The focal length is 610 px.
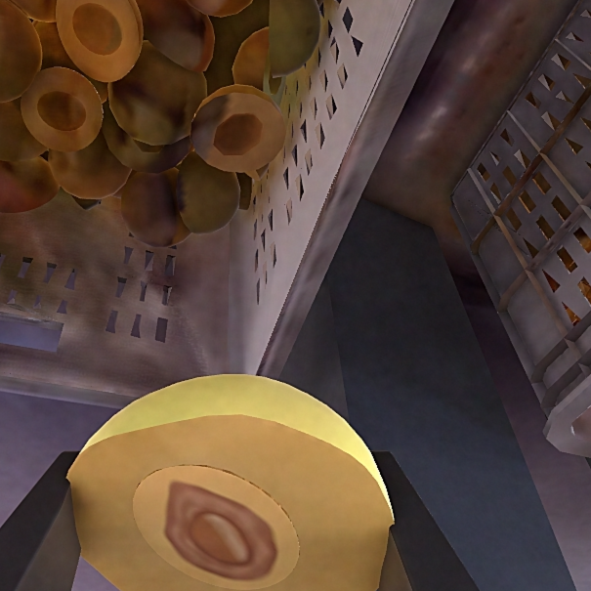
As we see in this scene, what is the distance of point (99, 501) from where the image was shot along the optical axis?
11.4cm

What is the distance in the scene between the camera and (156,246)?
48.2cm

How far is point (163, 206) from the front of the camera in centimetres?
45.6

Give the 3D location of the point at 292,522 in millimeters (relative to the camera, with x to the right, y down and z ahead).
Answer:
(-1, 42, 111)

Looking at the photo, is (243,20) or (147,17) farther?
(243,20)

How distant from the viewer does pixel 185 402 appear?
0.337ft

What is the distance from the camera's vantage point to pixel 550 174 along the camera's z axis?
0.472 metres

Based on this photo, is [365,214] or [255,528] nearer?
[255,528]

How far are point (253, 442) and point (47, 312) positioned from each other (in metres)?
0.350

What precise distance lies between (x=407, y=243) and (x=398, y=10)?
33.9cm

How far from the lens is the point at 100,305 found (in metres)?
0.433

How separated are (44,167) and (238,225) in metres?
0.167

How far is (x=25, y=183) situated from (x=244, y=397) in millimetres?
412

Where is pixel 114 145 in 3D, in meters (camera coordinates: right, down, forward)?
(-0.127, -0.105, 0.424)

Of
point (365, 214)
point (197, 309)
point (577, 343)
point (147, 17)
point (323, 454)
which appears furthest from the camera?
point (365, 214)

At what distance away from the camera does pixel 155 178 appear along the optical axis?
1.506 feet

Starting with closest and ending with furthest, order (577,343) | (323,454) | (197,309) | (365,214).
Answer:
(323,454)
(577,343)
(197,309)
(365,214)

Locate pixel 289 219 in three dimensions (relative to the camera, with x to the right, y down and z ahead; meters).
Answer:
(-0.004, -0.047, 0.375)

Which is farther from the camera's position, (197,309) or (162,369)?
(197,309)

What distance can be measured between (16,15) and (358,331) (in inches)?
11.73

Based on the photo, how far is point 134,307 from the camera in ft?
1.452

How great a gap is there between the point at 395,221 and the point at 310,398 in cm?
51.2

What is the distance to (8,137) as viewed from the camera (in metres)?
0.412
